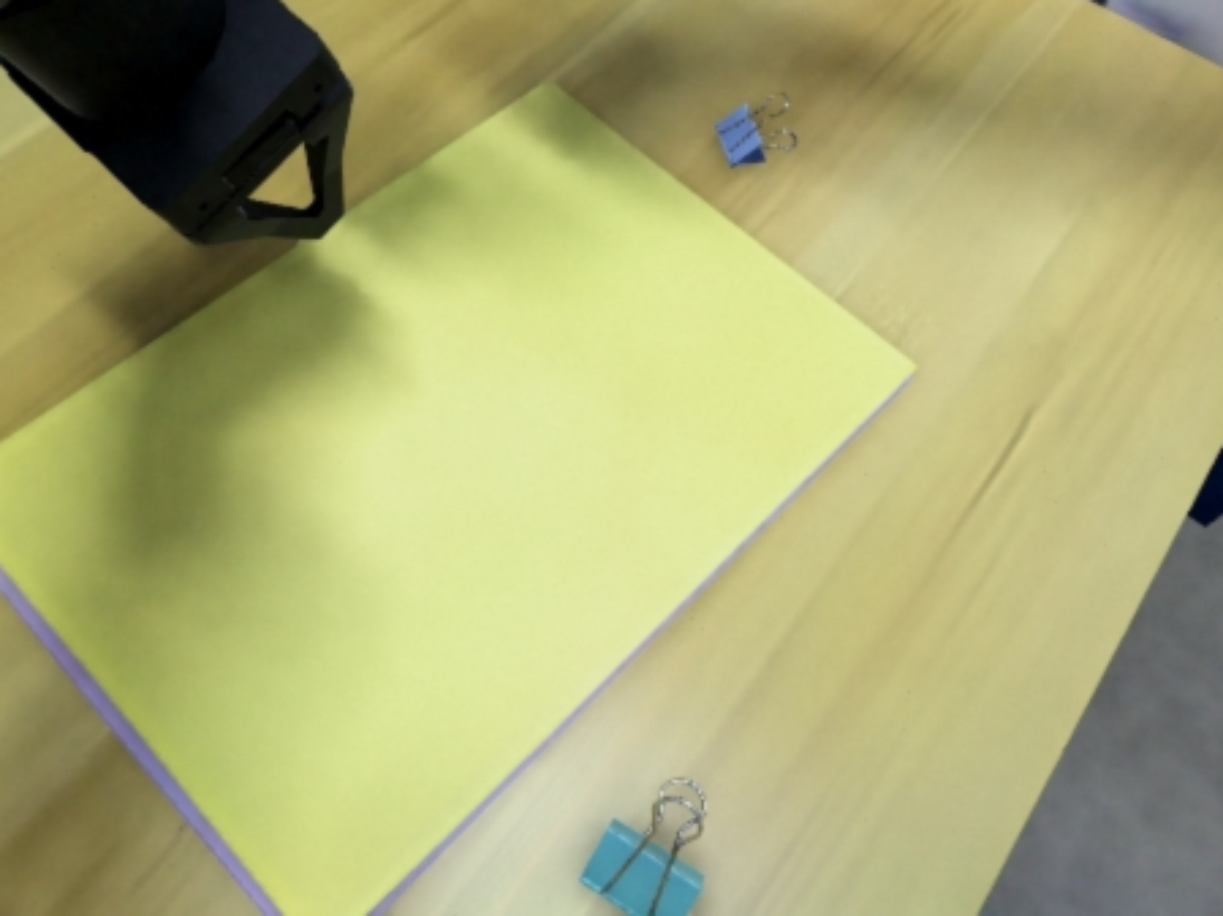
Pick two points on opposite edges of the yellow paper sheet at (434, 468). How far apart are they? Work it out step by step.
True span ≈ 29.2 cm
Endpoints: (127, 718), (734, 225)
Span in the image = sqrt((734 - 127)^2 + (718 - 225)^2) = 782 px
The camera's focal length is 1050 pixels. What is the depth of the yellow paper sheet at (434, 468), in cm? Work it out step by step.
Distance = focal length * true span / span in the image = 1050 * 29.2 / 782 = 39.2 cm
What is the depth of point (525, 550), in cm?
36.9
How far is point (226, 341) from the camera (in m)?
0.401
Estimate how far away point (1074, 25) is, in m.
0.532
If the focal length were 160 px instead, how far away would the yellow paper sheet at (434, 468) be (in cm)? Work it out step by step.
Distance = focal length * true span / span in the image = 160 * 29.2 / 782 = 6.0 cm
